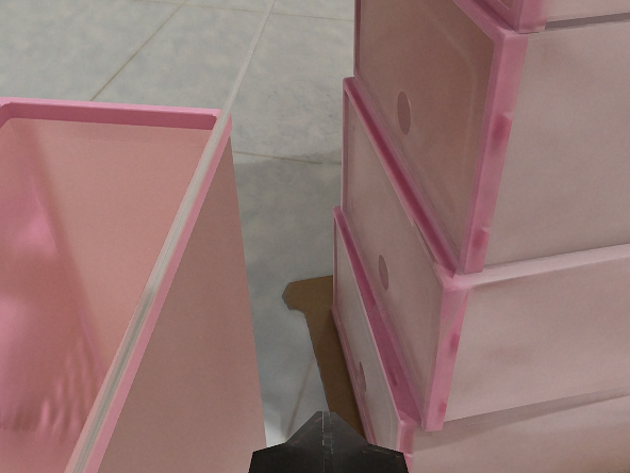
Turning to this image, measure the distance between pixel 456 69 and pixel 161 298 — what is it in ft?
0.499

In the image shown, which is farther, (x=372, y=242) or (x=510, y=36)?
(x=372, y=242)

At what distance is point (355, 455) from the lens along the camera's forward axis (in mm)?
104

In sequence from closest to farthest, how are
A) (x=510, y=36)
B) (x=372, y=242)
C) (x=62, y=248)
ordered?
(x=510, y=36), (x=62, y=248), (x=372, y=242)

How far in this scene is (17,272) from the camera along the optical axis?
34.9 centimetres

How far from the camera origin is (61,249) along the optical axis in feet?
1.277

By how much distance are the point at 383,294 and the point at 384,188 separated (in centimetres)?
8.4

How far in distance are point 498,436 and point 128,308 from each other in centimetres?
24.1

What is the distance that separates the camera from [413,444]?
15.45 inches

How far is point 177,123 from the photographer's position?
12.39 inches

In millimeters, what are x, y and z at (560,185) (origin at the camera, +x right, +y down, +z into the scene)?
(104, -21, 281)

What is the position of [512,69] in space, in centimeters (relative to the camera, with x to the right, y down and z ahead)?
(7.0, -5.9, 23.7)

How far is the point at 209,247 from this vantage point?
29.5 cm

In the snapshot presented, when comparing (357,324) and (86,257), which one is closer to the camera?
(86,257)

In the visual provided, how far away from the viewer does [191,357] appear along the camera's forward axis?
0.914 feet

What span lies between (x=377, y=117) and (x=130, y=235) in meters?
0.163

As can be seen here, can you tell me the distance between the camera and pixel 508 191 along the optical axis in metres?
0.276
